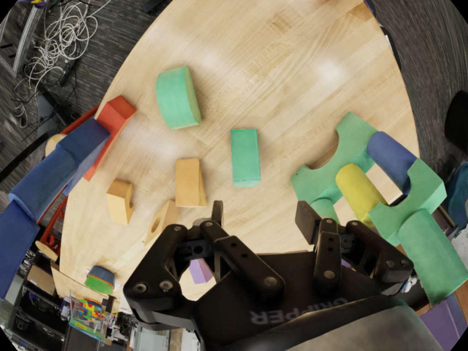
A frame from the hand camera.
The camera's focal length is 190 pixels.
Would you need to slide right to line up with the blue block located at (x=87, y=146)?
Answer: no
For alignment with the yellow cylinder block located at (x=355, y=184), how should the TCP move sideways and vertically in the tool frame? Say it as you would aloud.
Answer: right: eleven centimetres, then up: one centimetre
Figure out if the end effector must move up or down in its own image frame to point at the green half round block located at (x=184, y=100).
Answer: up
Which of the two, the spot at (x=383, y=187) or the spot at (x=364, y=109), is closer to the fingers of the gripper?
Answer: the spot at (x=364, y=109)
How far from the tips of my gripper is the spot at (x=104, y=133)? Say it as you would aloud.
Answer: twenty-one centimetres
